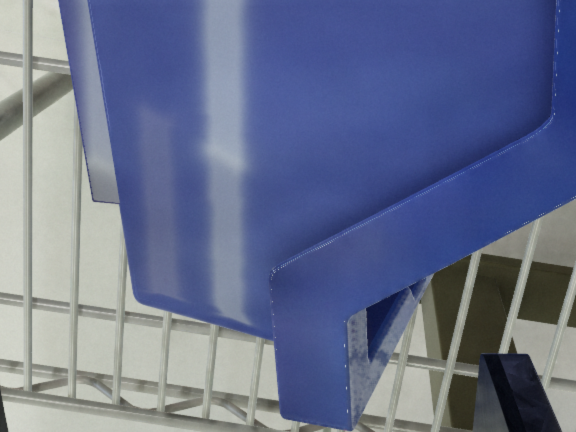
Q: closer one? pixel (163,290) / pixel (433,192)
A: pixel (433,192)
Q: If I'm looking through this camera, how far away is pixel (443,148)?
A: approx. 0.176 metres
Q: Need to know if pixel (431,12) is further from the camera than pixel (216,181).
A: no
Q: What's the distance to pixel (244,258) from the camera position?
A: approx. 0.210 metres
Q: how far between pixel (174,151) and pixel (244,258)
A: approx. 0.032 metres
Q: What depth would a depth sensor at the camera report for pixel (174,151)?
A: approx. 0.208 metres
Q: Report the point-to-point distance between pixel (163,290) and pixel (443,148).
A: approx. 0.090 metres
